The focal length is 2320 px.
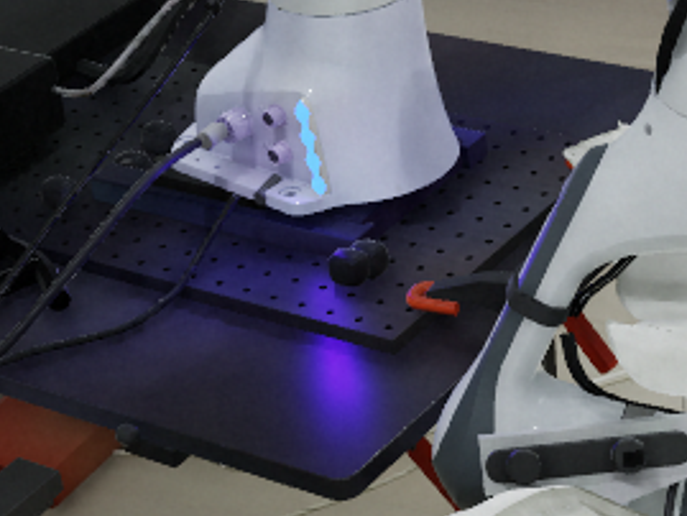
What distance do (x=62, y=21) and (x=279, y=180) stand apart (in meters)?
0.409

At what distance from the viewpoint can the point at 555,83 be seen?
1.934 metres

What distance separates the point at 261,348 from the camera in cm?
162.3

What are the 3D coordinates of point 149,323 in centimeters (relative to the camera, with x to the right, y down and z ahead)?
(-14.0, 4.7, 167.3)

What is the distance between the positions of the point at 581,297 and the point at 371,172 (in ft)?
0.944

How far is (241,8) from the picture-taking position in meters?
2.152

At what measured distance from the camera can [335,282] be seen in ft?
5.450

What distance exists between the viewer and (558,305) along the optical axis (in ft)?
4.742

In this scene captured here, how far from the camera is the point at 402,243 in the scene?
1704mm

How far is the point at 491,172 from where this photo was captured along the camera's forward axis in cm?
178.4

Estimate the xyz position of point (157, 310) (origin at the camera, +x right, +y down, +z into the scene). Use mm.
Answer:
(-134, 38, 1669)

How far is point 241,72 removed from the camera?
171.9 centimetres

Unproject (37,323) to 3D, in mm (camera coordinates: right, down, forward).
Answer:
(-224, 48, 1693)

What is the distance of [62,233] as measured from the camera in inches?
70.20
